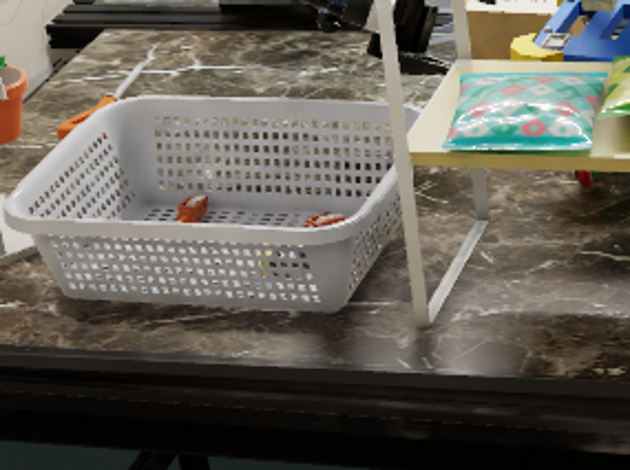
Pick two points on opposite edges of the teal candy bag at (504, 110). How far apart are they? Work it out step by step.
Actual span: about 12.0 cm
Endpoints: (455, 110), (596, 110)
Span in the image = 596 - 455 = 141 px
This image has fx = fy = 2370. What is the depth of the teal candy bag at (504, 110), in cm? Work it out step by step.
Distance from the camera = focal length * actual span / span in the image = 2370 * 12.0 / 141 = 201.7 cm
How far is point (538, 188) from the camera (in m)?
2.287
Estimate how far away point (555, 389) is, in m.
1.970
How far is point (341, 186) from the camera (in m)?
2.277
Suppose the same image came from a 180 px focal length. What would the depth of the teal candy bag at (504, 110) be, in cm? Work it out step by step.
Distance from the camera = focal length * actual span / span in the image = 180 * 12.0 / 141 = 15.3 cm
